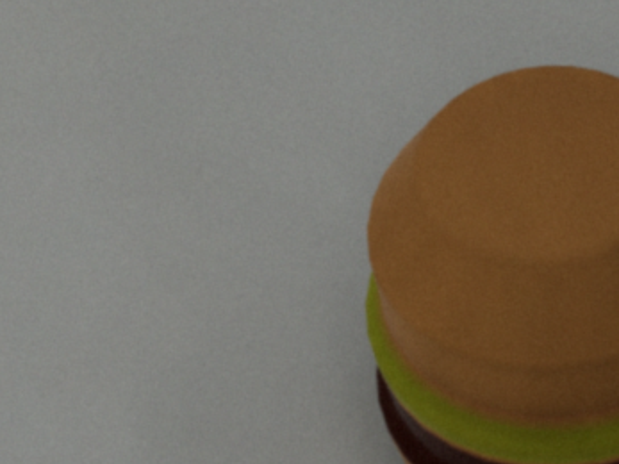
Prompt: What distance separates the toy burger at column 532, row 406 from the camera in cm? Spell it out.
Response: Thirty-eight centimetres

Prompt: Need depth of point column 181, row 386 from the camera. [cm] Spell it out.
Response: Forty-four centimetres

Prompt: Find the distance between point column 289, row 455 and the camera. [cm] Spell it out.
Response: Forty-two centimetres

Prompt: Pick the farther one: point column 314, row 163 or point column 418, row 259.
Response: Point column 314, row 163

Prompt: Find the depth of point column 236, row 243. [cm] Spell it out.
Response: Forty-five centimetres

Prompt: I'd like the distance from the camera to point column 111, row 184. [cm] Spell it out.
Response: Forty-six centimetres

